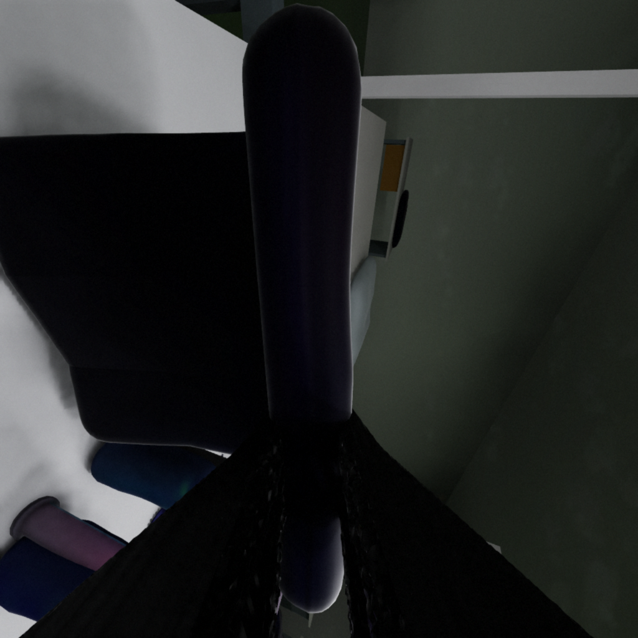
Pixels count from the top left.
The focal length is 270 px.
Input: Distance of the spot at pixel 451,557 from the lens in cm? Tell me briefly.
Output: Close to 3.6 cm.
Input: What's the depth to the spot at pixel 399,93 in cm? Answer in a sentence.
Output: The camera is 34.7 cm from the spot at pixel 399,93.
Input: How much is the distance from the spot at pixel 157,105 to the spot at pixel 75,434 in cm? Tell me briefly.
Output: Roughly 25.5 cm in a straight line.
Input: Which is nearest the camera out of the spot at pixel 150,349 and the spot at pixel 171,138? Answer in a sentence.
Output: The spot at pixel 171,138 is nearer.
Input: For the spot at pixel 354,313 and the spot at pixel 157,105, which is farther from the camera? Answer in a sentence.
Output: The spot at pixel 354,313, it's more distant.
